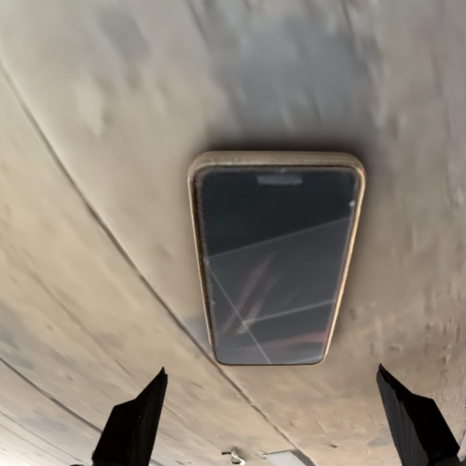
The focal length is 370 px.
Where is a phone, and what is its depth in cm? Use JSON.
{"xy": [257, 230], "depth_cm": 17.1}
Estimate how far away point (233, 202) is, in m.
0.162
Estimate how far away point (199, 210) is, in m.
0.165
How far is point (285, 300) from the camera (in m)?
0.200
